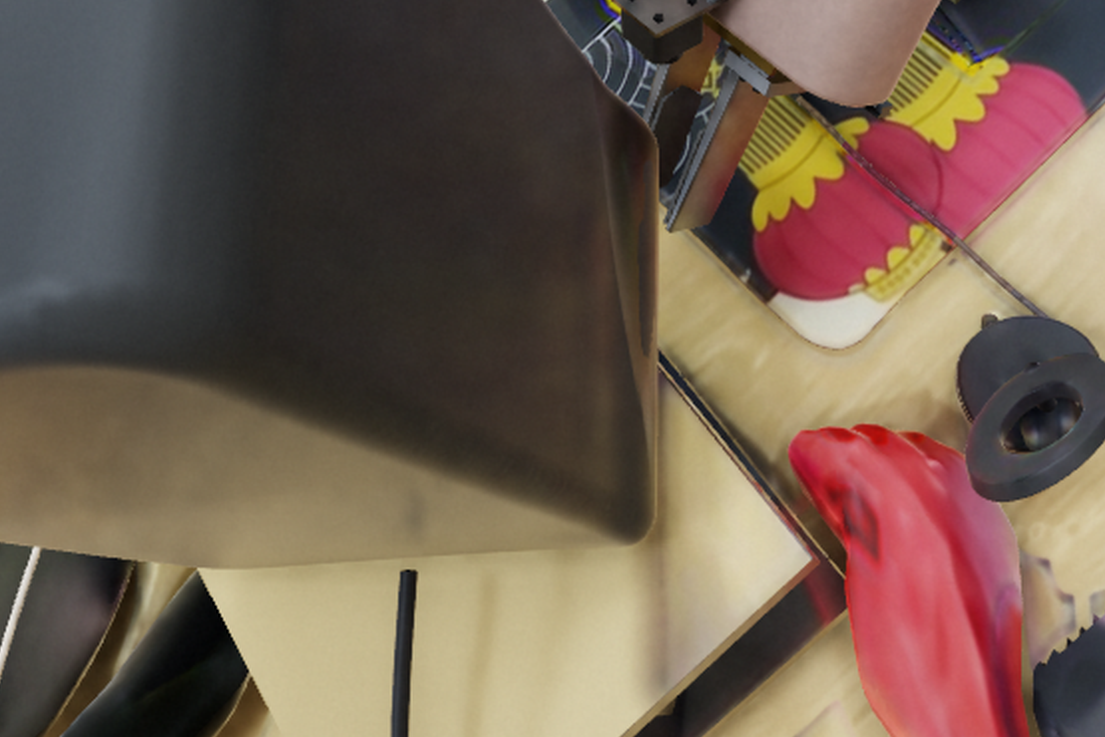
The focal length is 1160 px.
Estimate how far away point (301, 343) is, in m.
0.20
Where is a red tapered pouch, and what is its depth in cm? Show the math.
Location: (934, 552)
Opposite edges: (866, 697), (1021, 647)
Size in pixels = sqrt((1021 - 866)^2 + (697 - 647)^2) = 163 px
Actual size: about 6.4 cm
Depth = focal length * actual size / size in pixels = 1160 * 6.4 / 163 = 45.5 cm
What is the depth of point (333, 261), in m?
0.21
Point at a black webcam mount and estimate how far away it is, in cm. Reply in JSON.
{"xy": [1042, 365], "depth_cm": 45.2}
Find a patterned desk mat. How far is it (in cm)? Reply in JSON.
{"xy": [940, 138], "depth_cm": 55.1}
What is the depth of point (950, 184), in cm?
54.2
